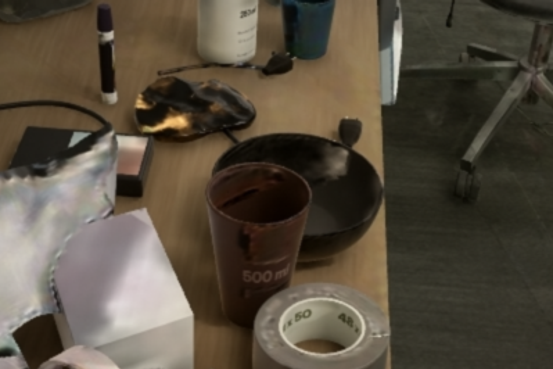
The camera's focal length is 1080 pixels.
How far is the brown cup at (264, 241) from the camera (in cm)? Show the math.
Physical span ~ 11.9 cm
Endpoints: (253, 162), (273, 295)
Span in the image = sqrt((273 - 253)**2 + (295 - 162)**2) = 134 px
Depth = focal length * physical span / span in the image = 1080 * 11.9 / 134 = 95.9 cm
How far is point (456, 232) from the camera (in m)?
2.304
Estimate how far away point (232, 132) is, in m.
1.235
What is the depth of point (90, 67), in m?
1.322
